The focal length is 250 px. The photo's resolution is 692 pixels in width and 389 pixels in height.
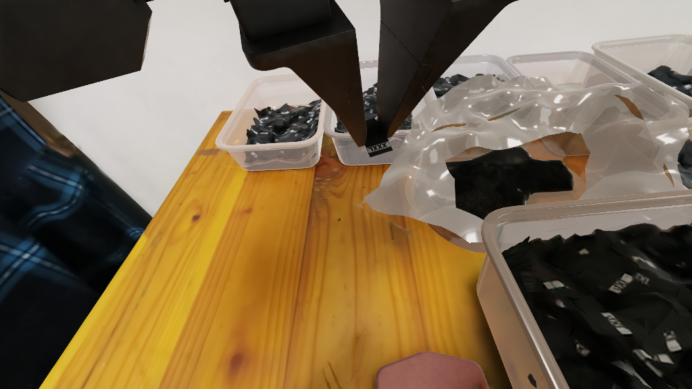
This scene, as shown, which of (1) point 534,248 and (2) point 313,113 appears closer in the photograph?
(1) point 534,248

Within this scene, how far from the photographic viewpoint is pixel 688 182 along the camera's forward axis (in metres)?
0.216

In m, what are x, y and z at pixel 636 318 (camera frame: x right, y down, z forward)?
(0.144, 0.061, 0.124)

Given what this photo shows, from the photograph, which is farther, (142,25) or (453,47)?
(453,47)

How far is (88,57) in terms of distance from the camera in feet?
0.168

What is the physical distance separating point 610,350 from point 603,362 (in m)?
0.010

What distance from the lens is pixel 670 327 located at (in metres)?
0.115

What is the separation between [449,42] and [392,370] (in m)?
0.162

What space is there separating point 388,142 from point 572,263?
0.139 m

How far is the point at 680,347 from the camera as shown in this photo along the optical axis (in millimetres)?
114

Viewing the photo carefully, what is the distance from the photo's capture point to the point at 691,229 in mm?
154

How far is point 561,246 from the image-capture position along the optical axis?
160 millimetres

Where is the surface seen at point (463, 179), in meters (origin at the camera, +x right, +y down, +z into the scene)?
(0.105, -0.014, 0.224)

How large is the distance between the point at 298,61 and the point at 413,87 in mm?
49

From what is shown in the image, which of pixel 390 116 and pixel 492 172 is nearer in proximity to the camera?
pixel 390 116

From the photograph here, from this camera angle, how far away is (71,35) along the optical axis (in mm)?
48

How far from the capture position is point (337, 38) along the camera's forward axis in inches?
2.48

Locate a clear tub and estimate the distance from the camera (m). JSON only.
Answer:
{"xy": [505, 319], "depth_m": 0.140}
